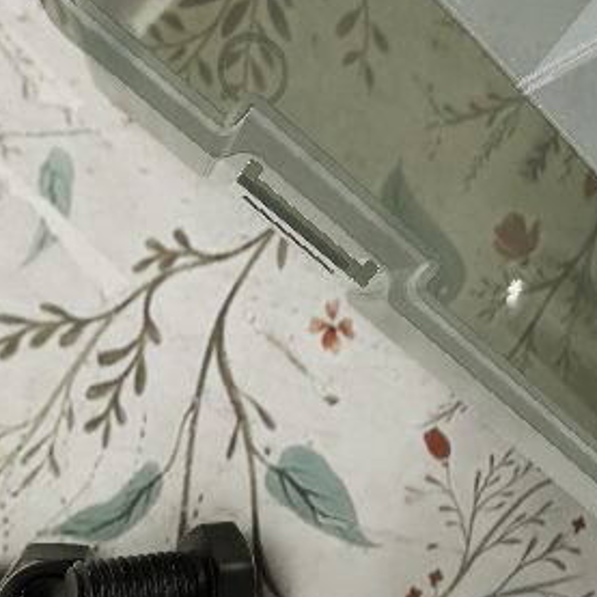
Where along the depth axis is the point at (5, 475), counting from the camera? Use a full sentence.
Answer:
From the look of it, the point at (5, 475) is 6.1in from the camera.
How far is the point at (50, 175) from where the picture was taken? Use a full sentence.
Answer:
The point at (50, 175) sits 6.2in from the camera.
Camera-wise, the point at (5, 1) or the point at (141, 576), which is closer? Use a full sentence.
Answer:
Between the point at (5, 1) and the point at (141, 576), the lens is nearest to the point at (141, 576).
